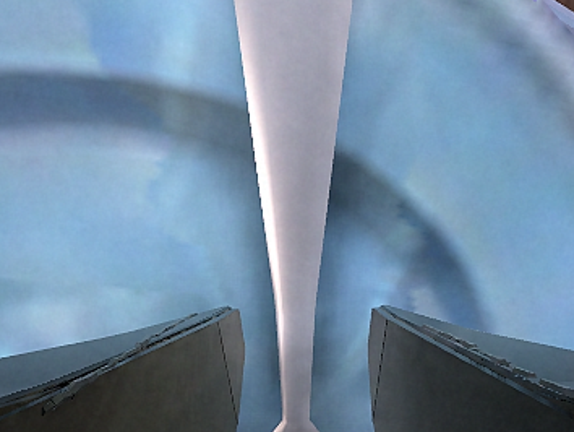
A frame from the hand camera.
Input: How far away from the viewer does the point at (41, 146) sit?
1. 83 millimetres
2. 45 millimetres
Output: 1
Input: Say whether the point at (496, 324) sits closer to the lens than the point at (456, 129) does.
1. No
2. Yes
Output: 1
Input: What's the camera depth reading for the point at (474, 31)?
1. 41 millimetres
2. 65 millimetres
3. 164 millimetres
4. 103 millimetres
Output: 2
